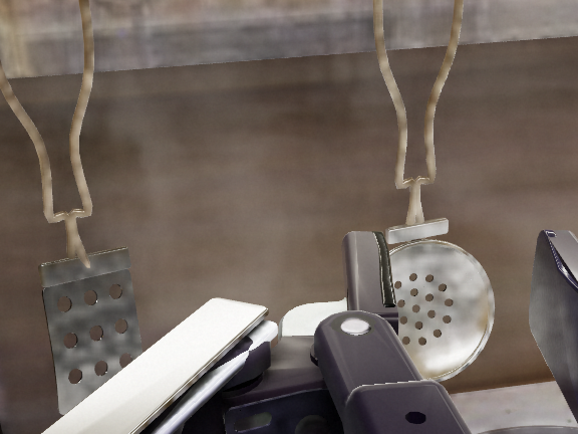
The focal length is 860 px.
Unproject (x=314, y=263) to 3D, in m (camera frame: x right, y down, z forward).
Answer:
(0.009, 0.017, 0.312)

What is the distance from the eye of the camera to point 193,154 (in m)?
0.290

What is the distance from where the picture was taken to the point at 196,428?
0.113m

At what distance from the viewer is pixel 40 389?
31.7 cm

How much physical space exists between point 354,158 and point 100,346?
0.358 ft

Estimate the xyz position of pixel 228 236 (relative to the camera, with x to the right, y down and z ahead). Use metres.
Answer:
(-0.021, 0.007, 0.303)

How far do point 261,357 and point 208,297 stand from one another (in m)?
0.195

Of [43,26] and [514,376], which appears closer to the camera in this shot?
[43,26]

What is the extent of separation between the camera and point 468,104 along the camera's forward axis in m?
0.296

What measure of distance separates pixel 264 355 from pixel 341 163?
184 mm

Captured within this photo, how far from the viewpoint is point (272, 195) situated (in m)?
0.299

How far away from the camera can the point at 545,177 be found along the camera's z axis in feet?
1.019

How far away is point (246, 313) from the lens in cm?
12.2

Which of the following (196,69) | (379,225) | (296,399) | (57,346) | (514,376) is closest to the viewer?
(296,399)

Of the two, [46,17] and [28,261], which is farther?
[28,261]

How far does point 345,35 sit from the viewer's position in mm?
256

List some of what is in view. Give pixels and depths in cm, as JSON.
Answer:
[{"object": "hanging grey plate", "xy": [74, 282], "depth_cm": 23.9}]

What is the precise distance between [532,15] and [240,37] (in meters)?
0.090
